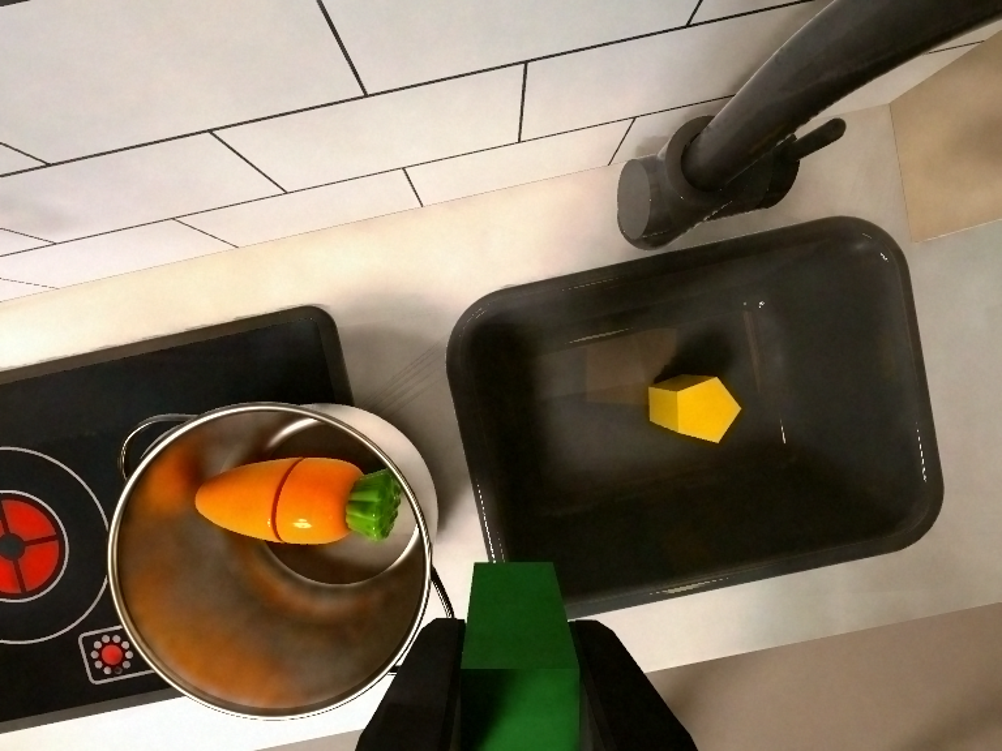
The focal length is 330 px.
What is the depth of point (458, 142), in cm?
13.0
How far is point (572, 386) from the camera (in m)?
0.238
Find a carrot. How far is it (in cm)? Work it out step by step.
Location: (326, 489)
Opposite edges: (195, 500), (400, 500)
Span in pixels = 400 − 195 = 205 px
Real span ≈ 8.5 cm
Distance from the camera = focal length × real span / span in pixels = 330 × 8.5 / 205 = 13.7 cm
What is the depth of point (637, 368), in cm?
23.7
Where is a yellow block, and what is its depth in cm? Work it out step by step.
Location: (705, 415)
Opposite edges: (685, 434), (700, 375)
Span in pixels = √((700 − 685)² + (434 − 375)²) = 61 px
Real span ≈ 3.9 cm
Distance from the camera = focal length × real span / span in pixels = 330 × 3.9 / 61 = 21.1 cm
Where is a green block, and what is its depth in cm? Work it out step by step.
Location: (521, 678)
Opposite edges: (461, 656), (576, 656)
Span in pixels = 576 − 461 = 115 px
Real span ≈ 2.6 cm
Distance from the camera = focal length × real span / span in pixels = 330 × 2.6 / 115 = 7.5 cm
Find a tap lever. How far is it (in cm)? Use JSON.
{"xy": [833, 132], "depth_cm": 11.2}
